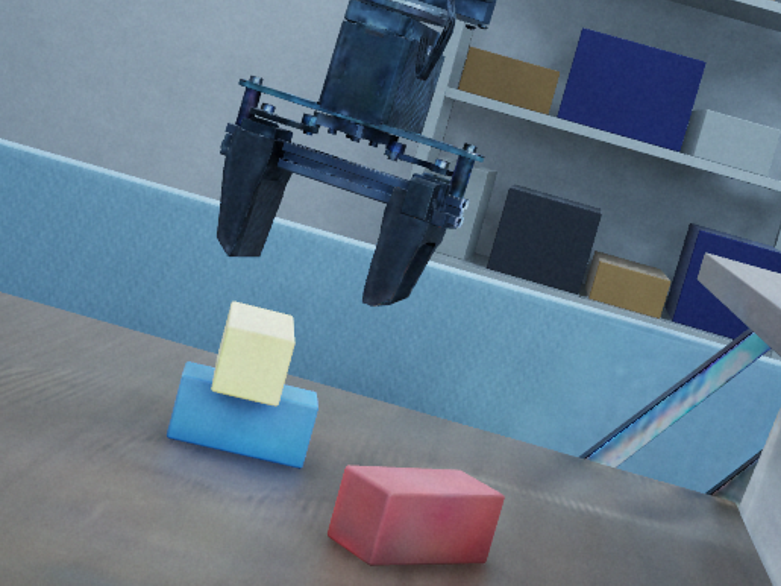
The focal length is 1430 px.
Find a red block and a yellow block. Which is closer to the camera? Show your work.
Red block: at (423, 500), depth ≈ 54.1 cm
Yellow block: at (260, 334), depth ≈ 60.2 cm
Depths: 54.1 < 60.2
Answer: red block
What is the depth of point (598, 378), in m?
1.013
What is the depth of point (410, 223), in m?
0.524
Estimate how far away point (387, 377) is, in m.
1.019
